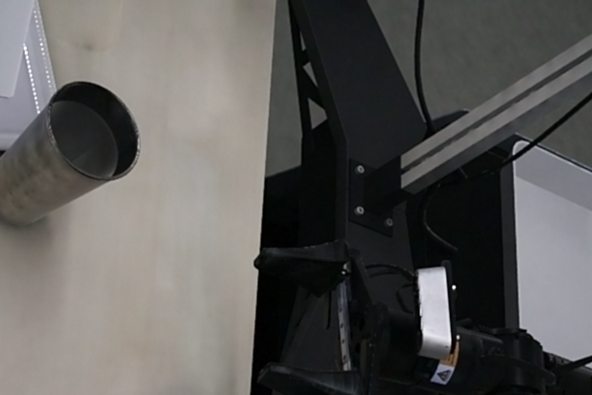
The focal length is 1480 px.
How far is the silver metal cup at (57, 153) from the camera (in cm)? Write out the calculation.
Actual span ≈ 7.9 cm
Edges: (38, 114), (79, 197)
Apparent span = √((79 - 38)² + (197 - 114)²) = 93 px
Depth = focal length × actual span / apparent span = 1480 × 7.9 / 93 = 125.7 cm
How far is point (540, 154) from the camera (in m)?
1.767
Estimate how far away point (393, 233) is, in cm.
159.0
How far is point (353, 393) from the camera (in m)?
1.129
